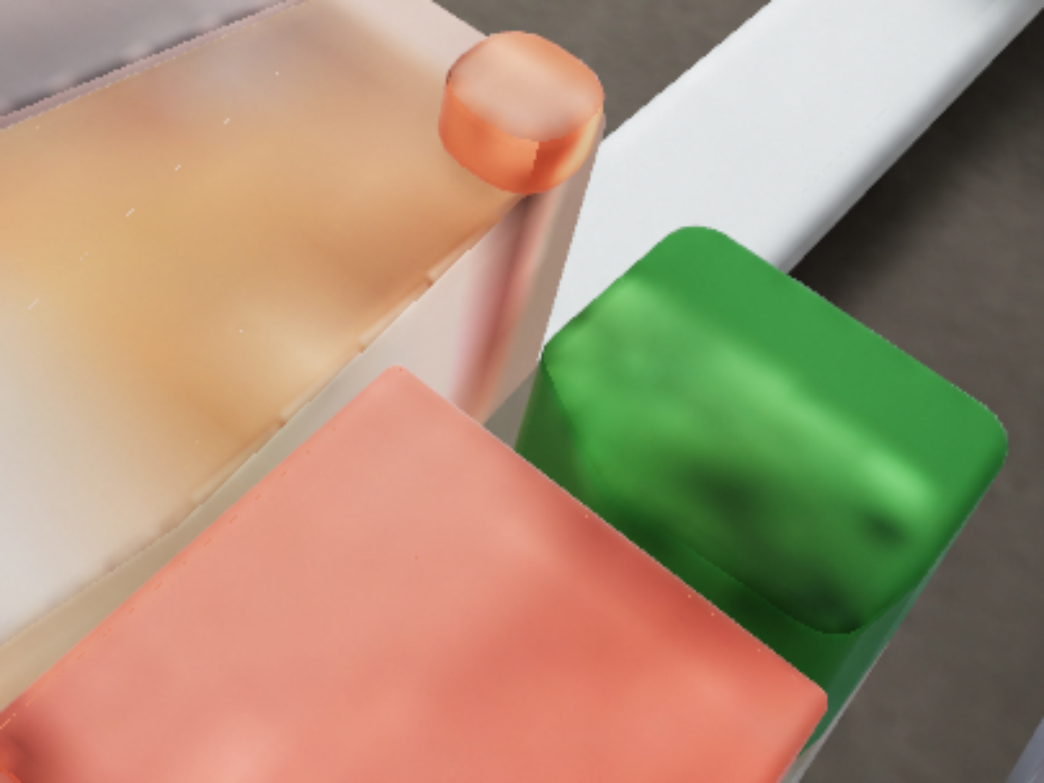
how far away is the orange cylinder from the camera in this shot around 0.252 m
How much jaw opening does the orange cylinder require? around 0.025 m
